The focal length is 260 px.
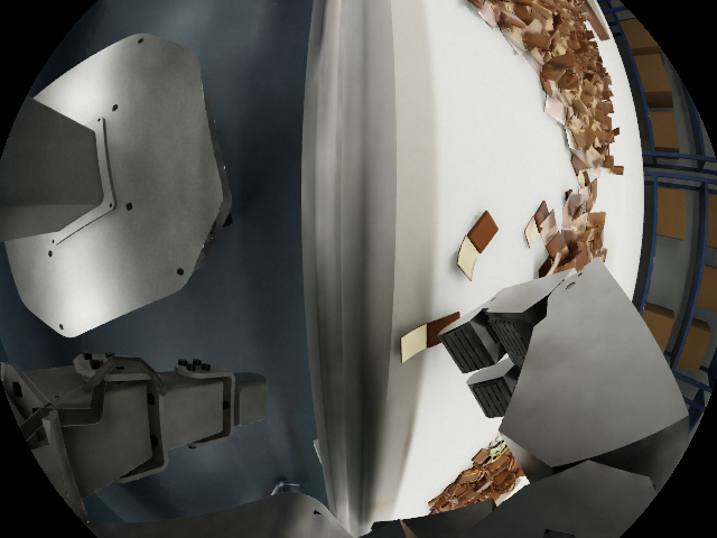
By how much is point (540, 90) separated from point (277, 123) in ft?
2.542

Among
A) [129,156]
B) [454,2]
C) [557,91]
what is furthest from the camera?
[129,156]

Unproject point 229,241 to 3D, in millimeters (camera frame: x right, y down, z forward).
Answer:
(-405, -86, 736)

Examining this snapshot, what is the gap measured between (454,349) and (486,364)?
16 millimetres

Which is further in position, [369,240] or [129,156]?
[129,156]

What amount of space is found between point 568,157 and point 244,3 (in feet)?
3.736

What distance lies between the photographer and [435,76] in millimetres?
102

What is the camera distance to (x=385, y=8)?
0.084 meters

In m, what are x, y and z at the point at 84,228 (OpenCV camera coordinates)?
(-0.466, -0.070, 0.256)

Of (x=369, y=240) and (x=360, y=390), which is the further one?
(x=360, y=390)

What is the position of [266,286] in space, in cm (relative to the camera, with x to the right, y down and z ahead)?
(-30.4, 5.7, 81.1)

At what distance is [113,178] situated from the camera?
267 mm

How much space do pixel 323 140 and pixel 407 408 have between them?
16.1 cm

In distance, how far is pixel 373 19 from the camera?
0.281 ft

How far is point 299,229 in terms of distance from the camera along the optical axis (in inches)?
32.22

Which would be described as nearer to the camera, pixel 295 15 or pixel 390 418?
pixel 390 418

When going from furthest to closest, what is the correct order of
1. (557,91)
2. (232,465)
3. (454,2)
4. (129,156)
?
(232,465)
(129,156)
(557,91)
(454,2)

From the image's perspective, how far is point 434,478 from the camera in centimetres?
18.3

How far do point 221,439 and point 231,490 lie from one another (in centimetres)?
151.6

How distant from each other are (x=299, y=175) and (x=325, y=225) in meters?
0.723

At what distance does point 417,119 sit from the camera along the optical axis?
0.339 ft

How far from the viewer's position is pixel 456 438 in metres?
0.175

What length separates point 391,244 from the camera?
11.1 centimetres
